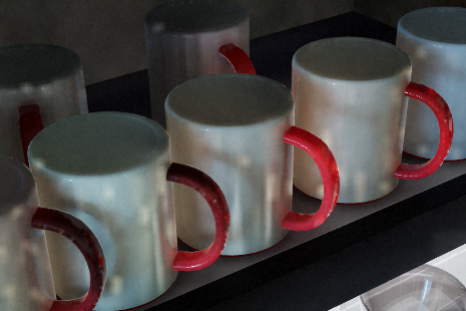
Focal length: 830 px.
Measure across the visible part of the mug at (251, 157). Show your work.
Real size ≈ 11.5 cm
Edge pixels: (209, 75), (289, 230)
Size in pixels = √((289 - 209)² + (230 - 75)²) = 174 px
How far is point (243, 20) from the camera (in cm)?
63.2
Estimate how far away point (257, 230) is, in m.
0.533
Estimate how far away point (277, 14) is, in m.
0.856
